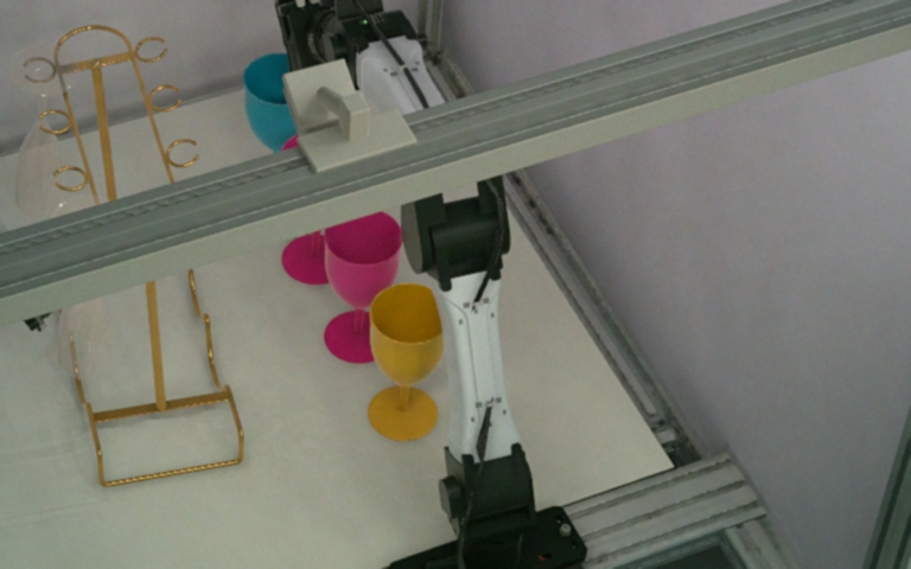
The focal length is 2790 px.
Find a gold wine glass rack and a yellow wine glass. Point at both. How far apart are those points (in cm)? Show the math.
Gold wine glass rack: at (104, 416), depth: about 291.0 cm
Yellow wine glass: at (406, 330), depth: about 294.3 cm
Difference across the image: about 32.7 cm
Depth difference = 294.3 - 291.0 = 3.3 cm
Total distance = sqrt(difference across the image^2 + depth difference^2) = sqrt(32.7^2 + 3.3^2) = 32.9 cm
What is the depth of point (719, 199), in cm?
282.3
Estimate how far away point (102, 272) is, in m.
1.843
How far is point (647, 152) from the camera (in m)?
2.959
